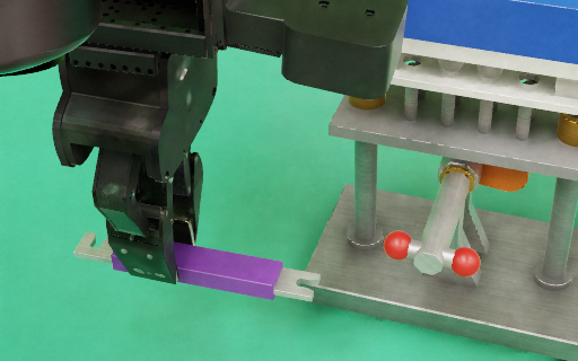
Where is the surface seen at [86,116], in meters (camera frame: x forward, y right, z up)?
(0.510, -0.094, 0.030)

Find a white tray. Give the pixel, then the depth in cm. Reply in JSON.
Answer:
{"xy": [513, 91], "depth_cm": 57.1}

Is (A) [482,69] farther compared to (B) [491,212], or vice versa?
(B) [491,212]

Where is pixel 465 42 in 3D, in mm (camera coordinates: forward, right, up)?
(555, 89, 70)

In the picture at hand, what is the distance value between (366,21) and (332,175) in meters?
0.327

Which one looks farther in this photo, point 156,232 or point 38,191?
point 38,191

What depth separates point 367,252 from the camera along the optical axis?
0.700 m

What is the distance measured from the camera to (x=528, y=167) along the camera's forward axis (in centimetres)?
59.3

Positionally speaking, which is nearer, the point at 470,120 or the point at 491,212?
the point at 470,120

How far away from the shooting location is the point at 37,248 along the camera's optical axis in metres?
0.740

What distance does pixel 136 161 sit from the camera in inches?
20.57

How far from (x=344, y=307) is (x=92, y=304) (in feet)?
0.528

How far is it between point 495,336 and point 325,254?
0.118 metres

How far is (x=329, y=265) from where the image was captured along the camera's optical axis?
0.692 metres

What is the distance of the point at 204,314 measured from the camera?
2.260 ft

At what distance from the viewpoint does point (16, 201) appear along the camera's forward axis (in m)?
0.778

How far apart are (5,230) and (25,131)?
0.367ft

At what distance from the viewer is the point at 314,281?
0.592 metres

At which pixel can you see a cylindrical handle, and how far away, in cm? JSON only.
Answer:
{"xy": [447, 199], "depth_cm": 60.1}

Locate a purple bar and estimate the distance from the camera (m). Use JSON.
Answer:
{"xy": [269, 273], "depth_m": 0.590}
